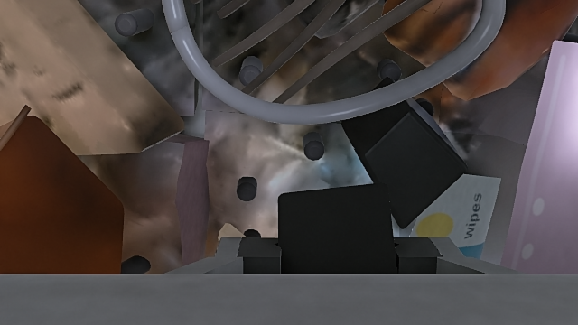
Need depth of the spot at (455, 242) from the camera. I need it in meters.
Roughly 0.202 metres.
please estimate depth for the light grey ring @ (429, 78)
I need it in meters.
Depth: 0.161 metres.
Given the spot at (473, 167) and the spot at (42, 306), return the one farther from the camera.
The spot at (473, 167).
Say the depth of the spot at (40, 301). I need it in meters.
Its depth is about 0.087 metres.
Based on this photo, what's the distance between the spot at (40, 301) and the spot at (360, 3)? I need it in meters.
Around 0.110 metres, point to point.
